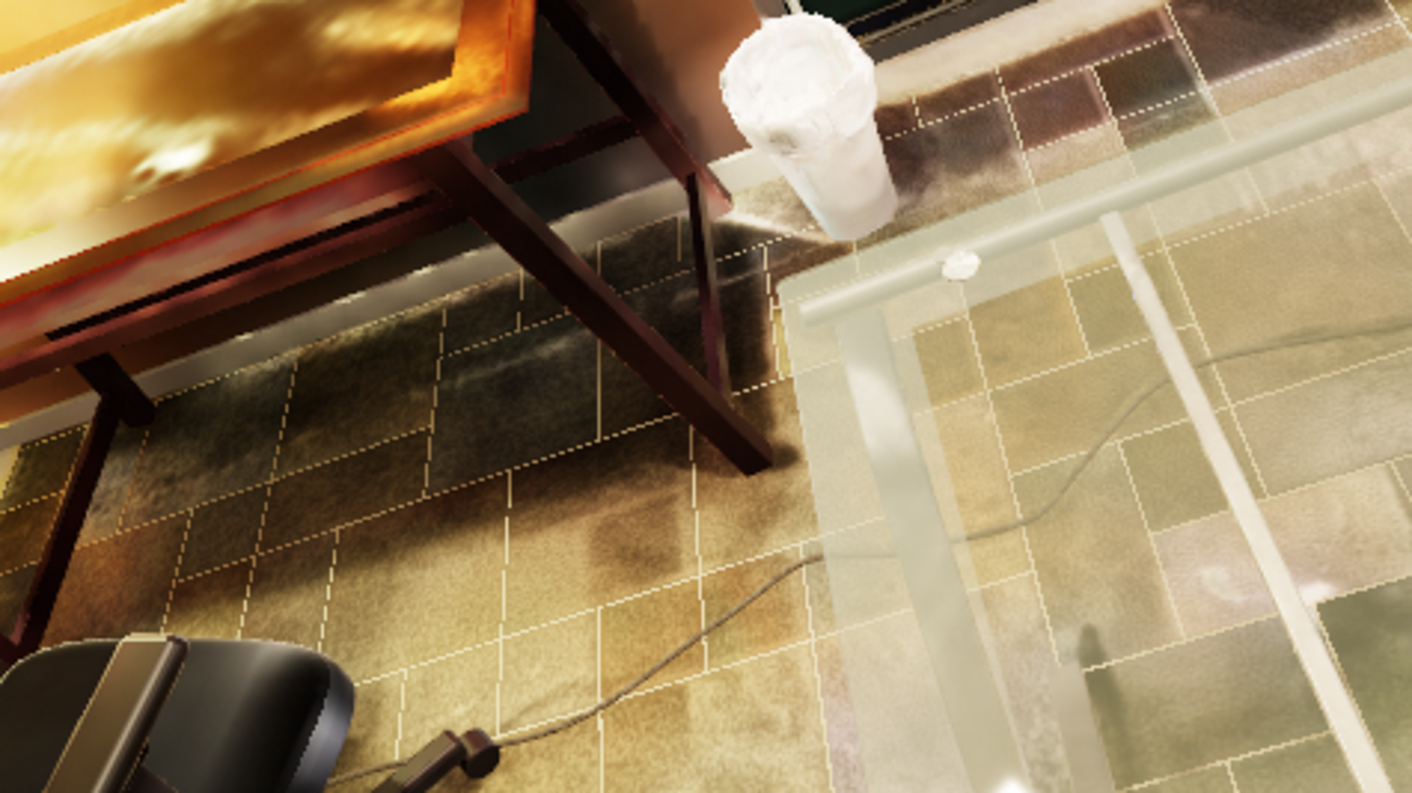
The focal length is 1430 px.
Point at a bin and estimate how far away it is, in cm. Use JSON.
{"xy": [818, 84], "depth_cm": 234.3}
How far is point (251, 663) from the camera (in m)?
1.60
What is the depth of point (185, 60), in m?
1.93
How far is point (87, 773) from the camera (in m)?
1.23
